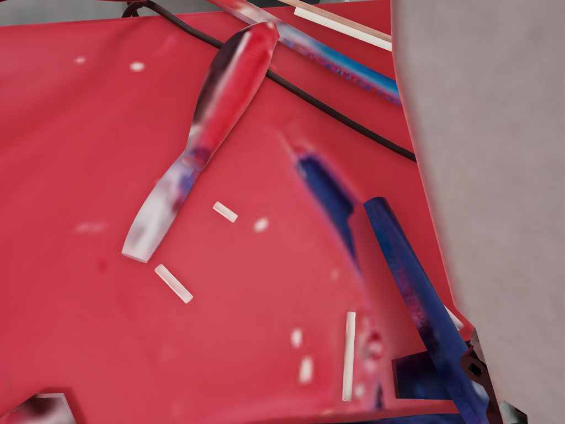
The camera depth at the surface at (382,231) is 231 mm.
Measured from the camera, the closer of the long thin wooden stick at pixel (362,37) and the short wooden offcut at pixel (351,327) is the short wooden offcut.
Of the surface at (434,26) and the long blue rod at pixel (379,86), the camera is closer to the surface at (434,26).
From the viewpoint of this photo, the surface at (249,55) is 248 mm away.
Measured from the camera, the surface at (468,184) is 84 mm away.
The surface at (547,72) sits 65 mm from the camera.
Along the camera's viewing axis, the surface at (285,44) is 276 mm out.
Between the short wooden offcut at pixel (351,327) and the long blue rod at pixel (379,86), the distance is 148 mm.
